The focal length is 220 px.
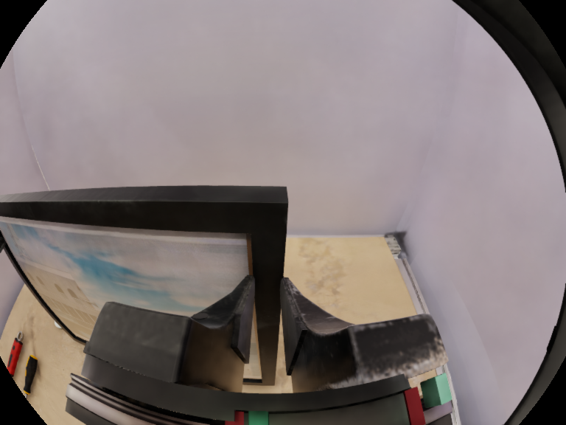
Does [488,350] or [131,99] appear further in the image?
[131,99]

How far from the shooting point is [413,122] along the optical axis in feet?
1.29

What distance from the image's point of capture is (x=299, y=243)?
54.2cm

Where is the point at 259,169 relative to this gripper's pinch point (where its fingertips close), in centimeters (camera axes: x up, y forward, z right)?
(13.4, 32.4, -4.2)

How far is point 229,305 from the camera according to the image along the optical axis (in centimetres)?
8.5

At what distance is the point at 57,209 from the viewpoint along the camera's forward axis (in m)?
0.10

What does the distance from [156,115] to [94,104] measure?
0.593 feet

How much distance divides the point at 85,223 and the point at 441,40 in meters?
0.61

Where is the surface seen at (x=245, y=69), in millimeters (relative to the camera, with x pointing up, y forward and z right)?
(256, 331, -67)

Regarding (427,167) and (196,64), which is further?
(427,167)

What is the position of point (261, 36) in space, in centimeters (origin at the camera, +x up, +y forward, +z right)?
(30.4, 29.2, -3.6)

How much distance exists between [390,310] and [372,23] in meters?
0.57

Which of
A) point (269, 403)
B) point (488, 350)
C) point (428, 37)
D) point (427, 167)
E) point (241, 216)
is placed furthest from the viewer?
point (427, 167)

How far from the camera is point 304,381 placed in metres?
0.07

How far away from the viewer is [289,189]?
0.50 meters

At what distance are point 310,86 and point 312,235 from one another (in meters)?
0.38

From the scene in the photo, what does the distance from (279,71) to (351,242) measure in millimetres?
438

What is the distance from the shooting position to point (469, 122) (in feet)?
0.96

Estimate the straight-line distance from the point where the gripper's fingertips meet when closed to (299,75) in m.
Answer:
0.35

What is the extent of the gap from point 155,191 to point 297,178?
0.39 m

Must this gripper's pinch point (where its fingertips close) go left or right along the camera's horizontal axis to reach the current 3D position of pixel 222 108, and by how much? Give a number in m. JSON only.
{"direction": "left", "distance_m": 0.105}

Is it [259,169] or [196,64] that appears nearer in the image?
[196,64]

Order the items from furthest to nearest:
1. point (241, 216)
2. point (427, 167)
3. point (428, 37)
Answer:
point (427, 167)
point (428, 37)
point (241, 216)

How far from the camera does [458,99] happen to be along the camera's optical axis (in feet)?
1.01

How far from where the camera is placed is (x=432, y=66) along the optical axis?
1.010 ft

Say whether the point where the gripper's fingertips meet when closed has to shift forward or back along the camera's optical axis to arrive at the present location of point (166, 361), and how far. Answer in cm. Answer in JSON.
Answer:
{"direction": "back", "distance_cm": 11.5}

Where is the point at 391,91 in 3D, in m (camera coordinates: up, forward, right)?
(0.241, 0.355, 0.218)
